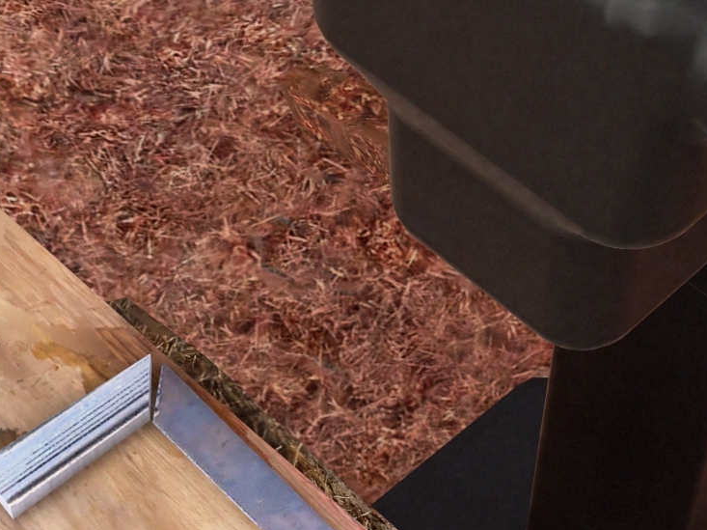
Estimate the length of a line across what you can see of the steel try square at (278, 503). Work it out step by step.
Real size ≈ 3.5 cm
Edge pixels: (257, 525), (293, 489)
Size in pixels = sqrt((293 - 257)^2 + (525 - 489)^2) = 51 px
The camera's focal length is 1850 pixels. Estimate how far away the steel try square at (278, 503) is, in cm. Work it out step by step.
Depth = focal length * real size / size in pixels = 1850 * 3.5 / 51 = 127.0 cm
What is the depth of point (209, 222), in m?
2.451
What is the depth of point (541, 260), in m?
1.018
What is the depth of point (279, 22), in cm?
268.3
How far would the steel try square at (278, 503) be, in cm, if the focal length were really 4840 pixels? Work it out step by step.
Depth = focal length * real size / size in pixels = 4840 * 3.5 / 51 = 332.2 cm
